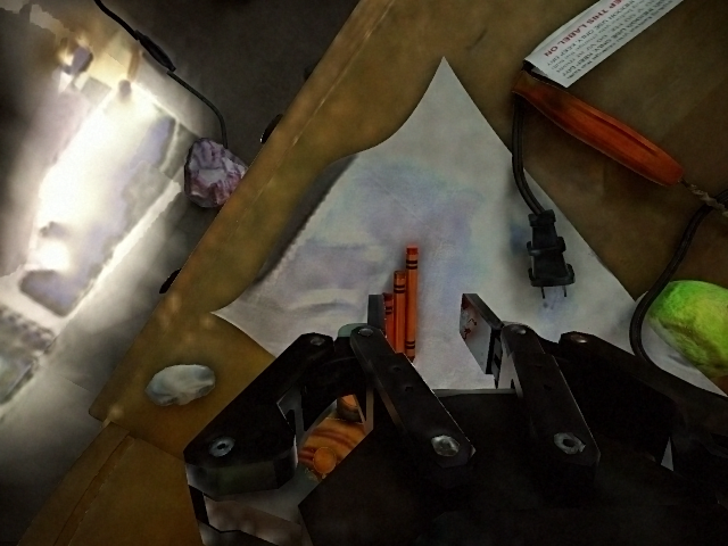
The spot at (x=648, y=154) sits 20.2 centimetres from the camera.
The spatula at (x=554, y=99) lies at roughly 19.1 centimetres from the camera.
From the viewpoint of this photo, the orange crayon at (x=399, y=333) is 24.2 centimetres away.
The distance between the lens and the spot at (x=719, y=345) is 19.3 centimetres.
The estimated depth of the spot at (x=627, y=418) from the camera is 10.2 centimetres.
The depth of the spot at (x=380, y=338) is 11.9 centimetres.
